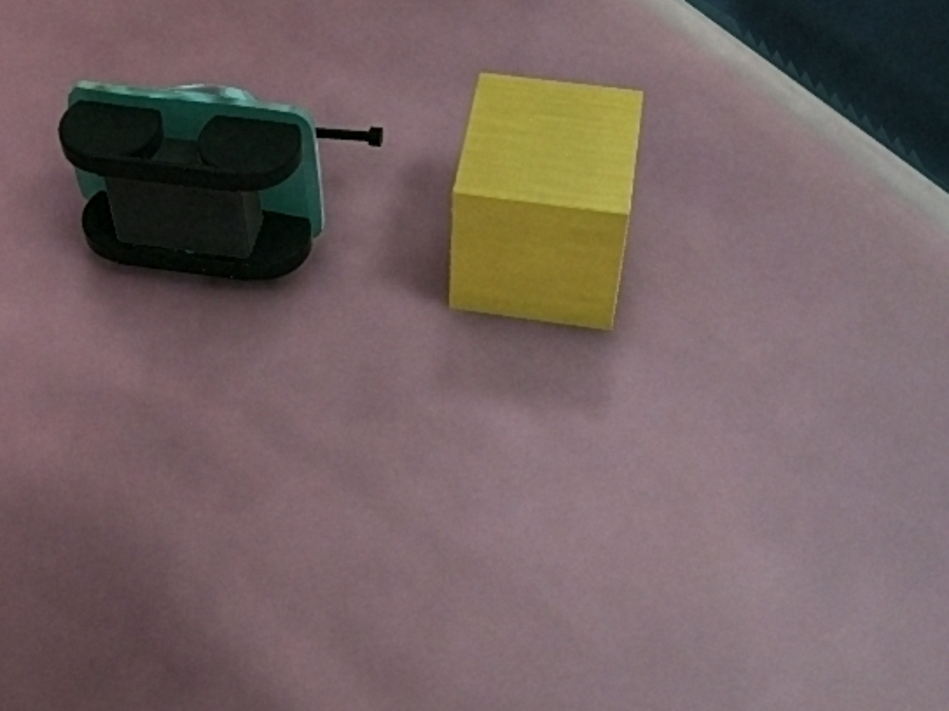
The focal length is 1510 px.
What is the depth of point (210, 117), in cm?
29.5
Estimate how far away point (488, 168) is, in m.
0.282
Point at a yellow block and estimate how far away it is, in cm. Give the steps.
Pixel: (544, 173)
Edges: (525, 317), (557, 82)
Size in pixels = √((557 − 525)² + (317 − 82)²) = 237 px
Actual size ≈ 4.7 cm
Depth = focal length × actual size ÷ size in pixels = 1510 × 4.7 ÷ 237 = 29.9 cm
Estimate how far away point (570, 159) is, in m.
0.284
